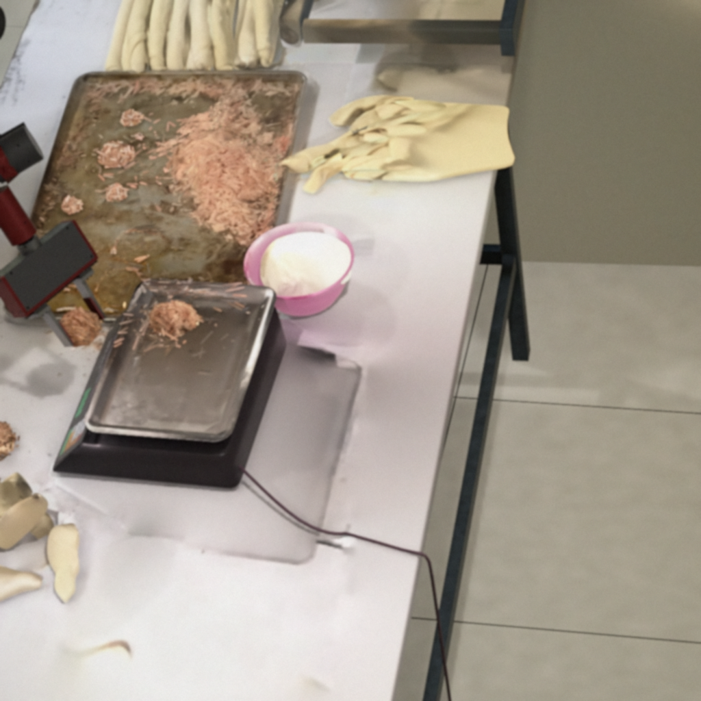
the shredded filling ball seen at (89, 326) camera distance:
3.92 m
greater camera distance (the spot at (504, 192), the spot at (133, 373)):
the spot at (504, 192)
line length the shredded filling ball seen at (89, 326) to the metal scale pan seen at (149, 397):
0.15 m
